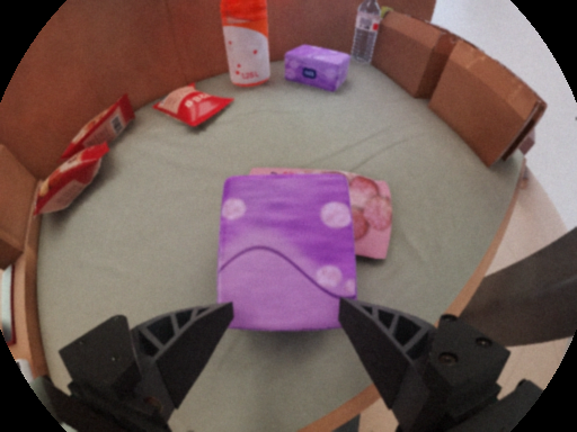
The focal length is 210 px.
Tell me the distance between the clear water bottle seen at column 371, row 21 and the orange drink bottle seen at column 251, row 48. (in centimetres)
Roughly 35.3 cm in a straight line.

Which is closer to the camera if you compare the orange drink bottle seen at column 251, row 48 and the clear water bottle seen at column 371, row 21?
Looks like the orange drink bottle.

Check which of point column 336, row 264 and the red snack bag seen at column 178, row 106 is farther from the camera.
The red snack bag seen at column 178, row 106 sits farther back.

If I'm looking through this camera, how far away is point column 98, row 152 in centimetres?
Point column 98, row 152 sits about 25.6 cm away.

